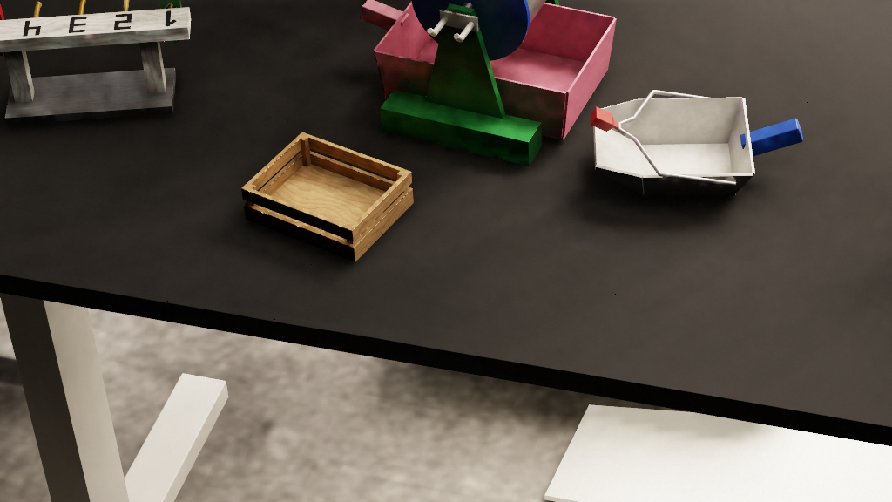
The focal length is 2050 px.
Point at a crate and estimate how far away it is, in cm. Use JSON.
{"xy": [295, 201], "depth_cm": 173.3}
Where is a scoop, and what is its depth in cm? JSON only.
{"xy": [659, 166], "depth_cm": 175.1}
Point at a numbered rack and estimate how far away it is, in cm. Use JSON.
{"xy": [136, 93], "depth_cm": 185.6}
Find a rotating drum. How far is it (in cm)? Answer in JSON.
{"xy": [462, 24], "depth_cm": 172.3}
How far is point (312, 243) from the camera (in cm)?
169.4
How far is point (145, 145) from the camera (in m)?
1.813
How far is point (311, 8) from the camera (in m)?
1.965
